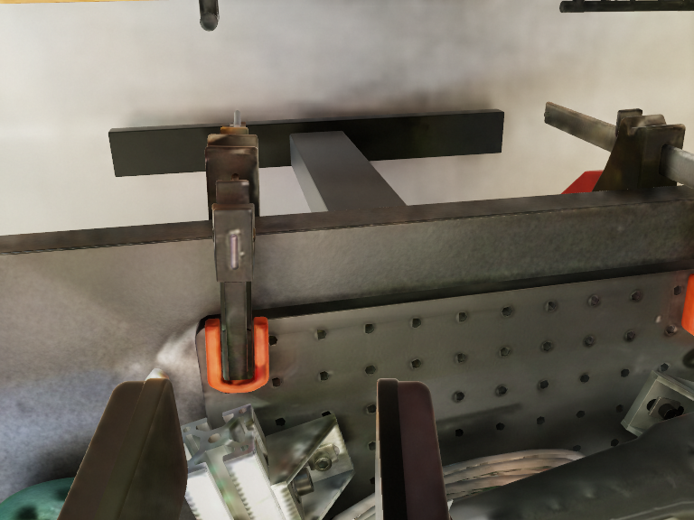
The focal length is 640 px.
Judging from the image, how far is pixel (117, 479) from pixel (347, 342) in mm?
265

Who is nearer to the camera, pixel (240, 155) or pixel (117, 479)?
pixel (117, 479)

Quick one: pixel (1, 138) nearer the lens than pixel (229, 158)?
no

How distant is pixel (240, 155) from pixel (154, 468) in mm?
274

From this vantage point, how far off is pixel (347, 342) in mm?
335

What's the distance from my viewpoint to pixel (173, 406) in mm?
89

